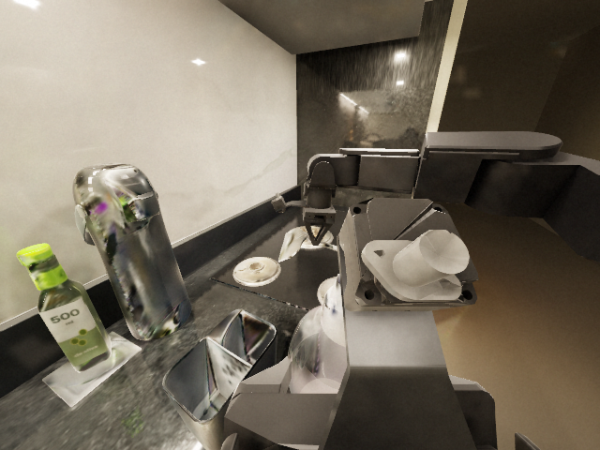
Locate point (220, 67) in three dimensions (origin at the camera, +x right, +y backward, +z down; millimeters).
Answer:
(-230, -605, -455)

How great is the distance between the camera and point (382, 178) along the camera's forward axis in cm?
39.8

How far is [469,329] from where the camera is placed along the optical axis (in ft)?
4.900

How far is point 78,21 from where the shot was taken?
0.339 meters

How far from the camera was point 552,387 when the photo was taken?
1.149 metres

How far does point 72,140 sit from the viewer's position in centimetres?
35.5

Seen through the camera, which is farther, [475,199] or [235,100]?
[235,100]

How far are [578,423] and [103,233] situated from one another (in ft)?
6.607

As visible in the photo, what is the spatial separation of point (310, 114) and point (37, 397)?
118.2cm

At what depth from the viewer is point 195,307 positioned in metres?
0.477

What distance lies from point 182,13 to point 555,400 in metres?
2.223

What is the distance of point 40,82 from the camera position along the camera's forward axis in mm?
315

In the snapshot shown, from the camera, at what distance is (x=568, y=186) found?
281 mm

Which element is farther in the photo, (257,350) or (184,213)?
(184,213)

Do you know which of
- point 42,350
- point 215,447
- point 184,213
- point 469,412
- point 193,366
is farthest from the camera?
point 184,213

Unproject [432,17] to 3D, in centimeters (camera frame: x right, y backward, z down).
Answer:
(48.1, -75.8, -75.4)

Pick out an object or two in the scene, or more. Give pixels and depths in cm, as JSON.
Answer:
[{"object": "burner", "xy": [247, 273], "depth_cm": 56.8}, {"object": "square tray", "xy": [72, 391], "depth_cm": 31.7}, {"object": "green olive oil bottle", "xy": [83, 337], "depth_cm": 32.7}]

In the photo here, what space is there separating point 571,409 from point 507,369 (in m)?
0.242
